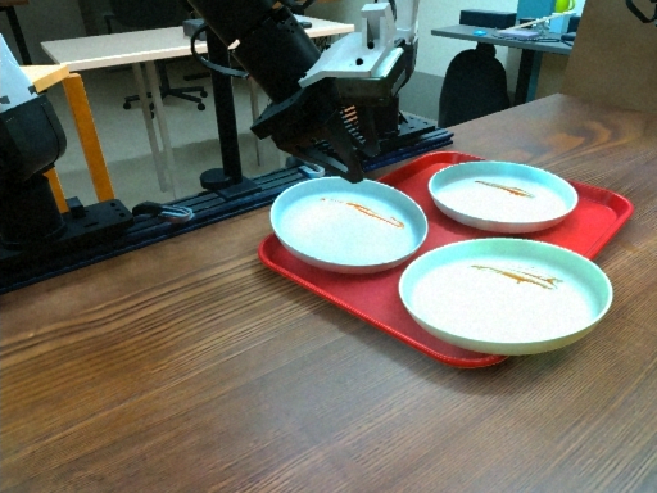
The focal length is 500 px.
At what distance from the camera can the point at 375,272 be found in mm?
538

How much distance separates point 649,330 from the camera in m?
0.45

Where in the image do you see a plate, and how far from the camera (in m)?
[492,190], 0.691 m

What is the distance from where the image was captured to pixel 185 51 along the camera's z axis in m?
1.86

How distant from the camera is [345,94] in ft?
1.21

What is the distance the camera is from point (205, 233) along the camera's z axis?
630 millimetres

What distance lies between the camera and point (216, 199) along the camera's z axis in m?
0.66

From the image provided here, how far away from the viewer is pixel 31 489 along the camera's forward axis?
338mm

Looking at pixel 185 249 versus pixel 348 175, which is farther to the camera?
pixel 185 249

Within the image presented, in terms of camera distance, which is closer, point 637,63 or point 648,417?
point 648,417

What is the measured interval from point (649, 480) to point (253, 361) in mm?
302

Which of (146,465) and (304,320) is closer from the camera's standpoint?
(146,465)

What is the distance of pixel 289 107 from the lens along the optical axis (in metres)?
0.38

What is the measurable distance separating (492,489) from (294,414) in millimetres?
149

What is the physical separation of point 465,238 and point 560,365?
0.682 feet

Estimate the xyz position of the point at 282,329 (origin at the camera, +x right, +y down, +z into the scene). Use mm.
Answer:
(-43, 78, 470)

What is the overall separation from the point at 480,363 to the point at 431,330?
4.7 cm

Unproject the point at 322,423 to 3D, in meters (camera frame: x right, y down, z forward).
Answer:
(-0.004, 0.134, 0.377)
